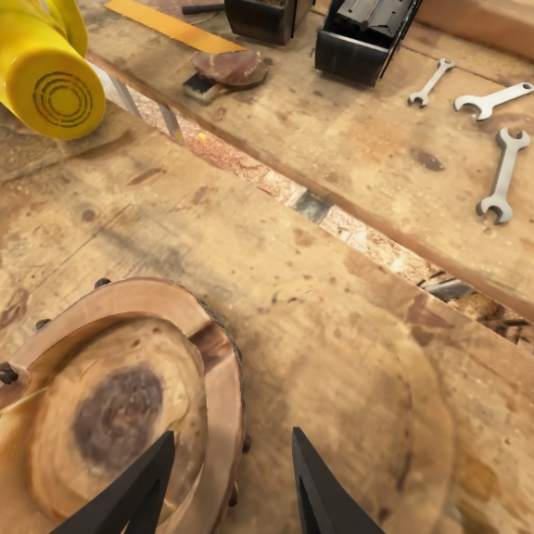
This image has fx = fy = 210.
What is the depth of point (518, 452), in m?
0.14
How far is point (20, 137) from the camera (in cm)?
24.3
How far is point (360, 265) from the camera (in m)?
0.19
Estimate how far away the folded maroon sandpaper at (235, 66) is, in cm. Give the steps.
Actual size: about 9.4 cm
Opposite edges: (194, 68), (266, 66)
Size in the image = sqrt((266 - 194)^2 + (68 - 66)^2) = 72 px
Distance = focal length * actual size / size in the image = 210 * 9.4 / 72 = 27.4 cm
